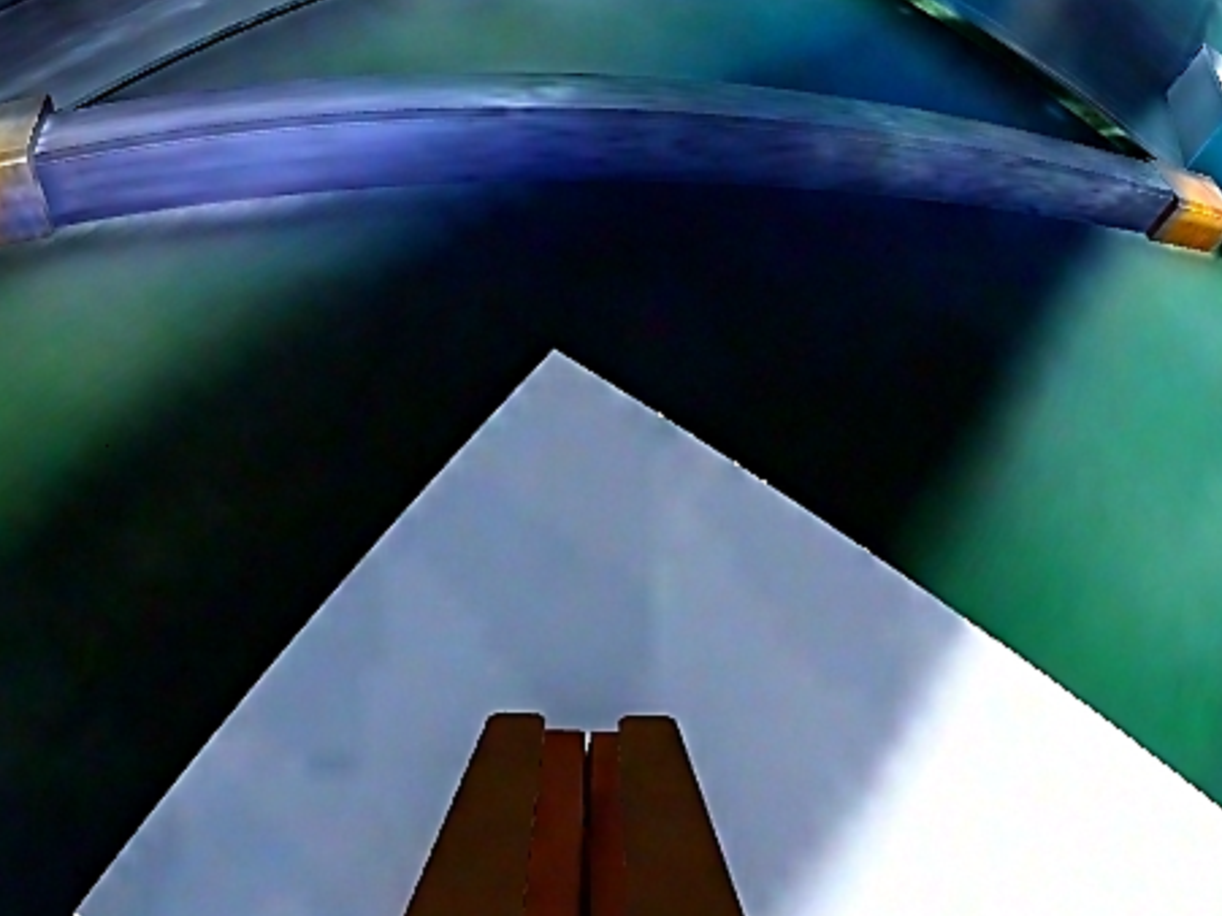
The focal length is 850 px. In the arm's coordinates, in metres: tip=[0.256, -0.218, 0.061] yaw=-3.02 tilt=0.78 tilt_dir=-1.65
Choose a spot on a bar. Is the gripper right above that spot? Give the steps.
Bar: at (350, 126)
Where the gripper would land: (521, 850)
Gap right in the image ≈ -0.048 m
Gap up in the image ≈ 0.165 m
Image right, in the arm's axes = (cos(yaw), sin(yaw)) = (cos(-3.02), sin(-3.02)) = (-0.993, -0.121)
Image up, in the arm's axes = (-sin(yaw), cos(yaw)) = (0.121, -0.993)
Move = gap right × image right + gap up × image up = -0.048 × (-0.993, -0.121) + 0.165 × (0.121, -0.993) = (0.068, -0.158) m
Target = tip + move = (0.256, -0.218) + (0.068, -0.158) = (0.324, -0.376) m
Distance to move = √(0.068² + (-0.158)²) = 0.172 m
Lined up (within 0.02 m)? 0.172 ≥ 0.02, so no
